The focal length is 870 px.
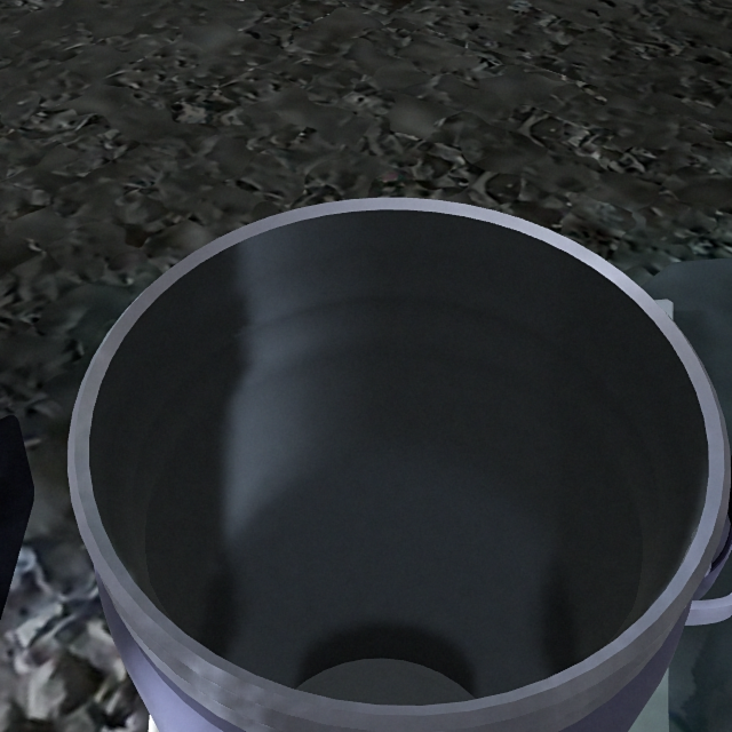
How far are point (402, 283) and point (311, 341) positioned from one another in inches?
0.61

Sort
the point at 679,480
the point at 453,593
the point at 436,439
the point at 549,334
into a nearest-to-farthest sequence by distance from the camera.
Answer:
1. the point at 679,480
2. the point at 549,334
3. the point at 436,439
4. the point at 453,593

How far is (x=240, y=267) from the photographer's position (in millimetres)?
105

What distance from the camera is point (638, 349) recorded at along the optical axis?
0.098 metres

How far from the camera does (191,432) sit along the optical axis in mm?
116

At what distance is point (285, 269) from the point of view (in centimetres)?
11.0

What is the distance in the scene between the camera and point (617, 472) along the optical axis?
11.2cm

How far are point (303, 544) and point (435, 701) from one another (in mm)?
68

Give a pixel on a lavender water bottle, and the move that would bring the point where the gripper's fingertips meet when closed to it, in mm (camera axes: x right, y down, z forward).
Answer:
(379, 557), offset (1, 26, 52)

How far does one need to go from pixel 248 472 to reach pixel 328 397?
0.057 ft

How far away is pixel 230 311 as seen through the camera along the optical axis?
0.108 meters

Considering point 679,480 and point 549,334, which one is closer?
point 679,480

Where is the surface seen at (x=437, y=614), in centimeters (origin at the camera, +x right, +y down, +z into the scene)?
(1.5, 5.4, 18.8)

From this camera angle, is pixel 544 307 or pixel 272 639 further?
pixel 272 639

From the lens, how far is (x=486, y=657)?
186 mm

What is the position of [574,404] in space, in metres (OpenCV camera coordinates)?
(0.027, 0.005, 0.113)

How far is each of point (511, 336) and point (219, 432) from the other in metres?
0.043

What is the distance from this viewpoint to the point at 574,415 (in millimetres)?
117
